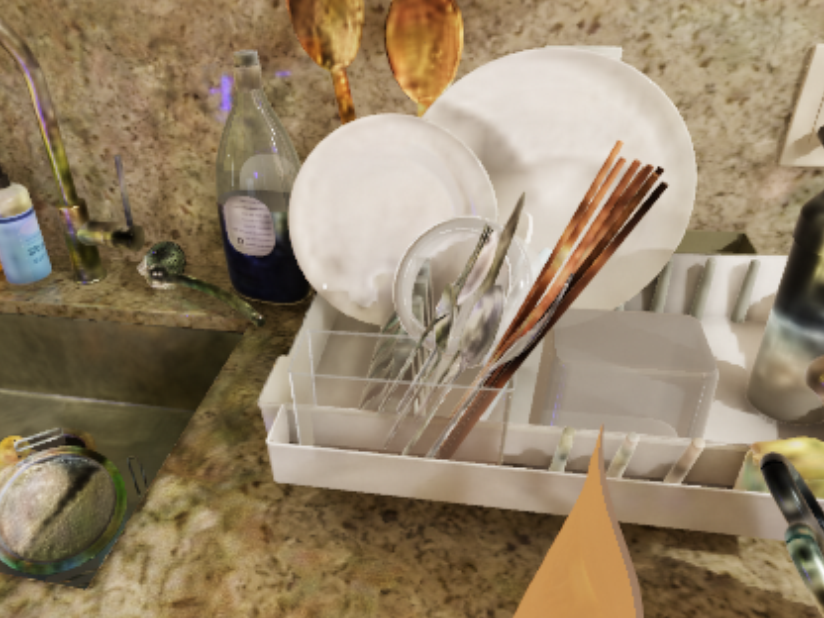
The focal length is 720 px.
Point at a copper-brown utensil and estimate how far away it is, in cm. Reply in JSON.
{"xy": [545, 302], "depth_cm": 42.5}
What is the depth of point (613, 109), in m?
0.619
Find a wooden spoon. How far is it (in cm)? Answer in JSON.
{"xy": [432, 32], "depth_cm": 66.0}
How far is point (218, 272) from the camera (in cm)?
95.1
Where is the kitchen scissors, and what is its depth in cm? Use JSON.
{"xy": [809, 521], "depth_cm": 31.8}
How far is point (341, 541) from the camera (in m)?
0.558
